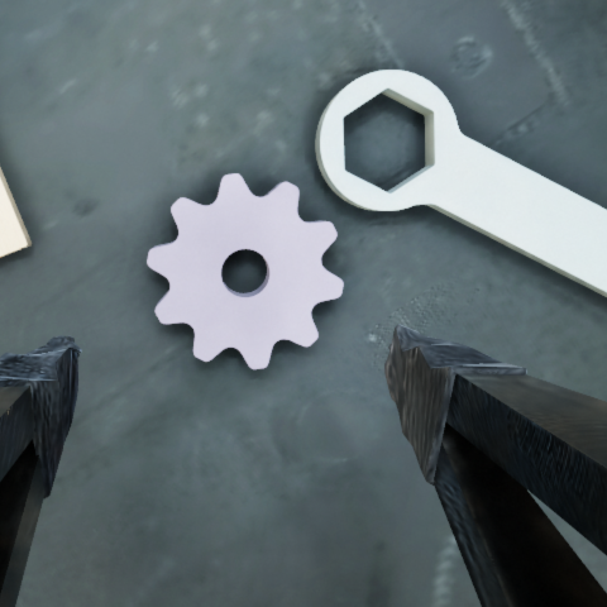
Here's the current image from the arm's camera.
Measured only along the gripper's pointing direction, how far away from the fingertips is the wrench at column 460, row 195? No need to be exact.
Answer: approximately 6 cm
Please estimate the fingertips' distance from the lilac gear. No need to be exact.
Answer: approximately 5 cm
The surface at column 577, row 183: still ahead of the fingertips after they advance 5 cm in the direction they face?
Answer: yep
